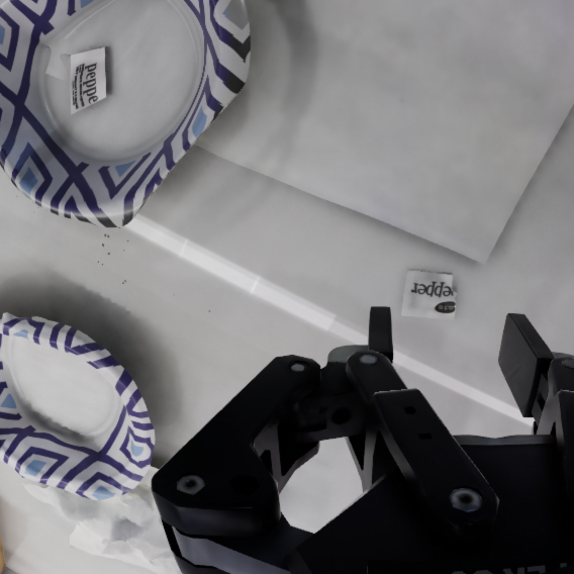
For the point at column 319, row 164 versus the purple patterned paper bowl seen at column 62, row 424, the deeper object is the purple patterned paper bowl seen at column 62, row 424.
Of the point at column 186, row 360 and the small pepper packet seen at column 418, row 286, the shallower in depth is the small pepper packet seen at column 418, row 286.
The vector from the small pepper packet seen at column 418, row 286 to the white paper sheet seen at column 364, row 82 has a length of 10.4 cm.
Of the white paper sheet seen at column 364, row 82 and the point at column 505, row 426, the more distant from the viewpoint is the point at column 505, row 426.
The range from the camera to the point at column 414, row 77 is 19.2 cm.
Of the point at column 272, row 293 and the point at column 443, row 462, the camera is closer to the point at column 443, row 462.
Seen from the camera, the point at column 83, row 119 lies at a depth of 22.6 cm.
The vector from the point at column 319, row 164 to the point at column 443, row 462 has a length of 16.7 cm.
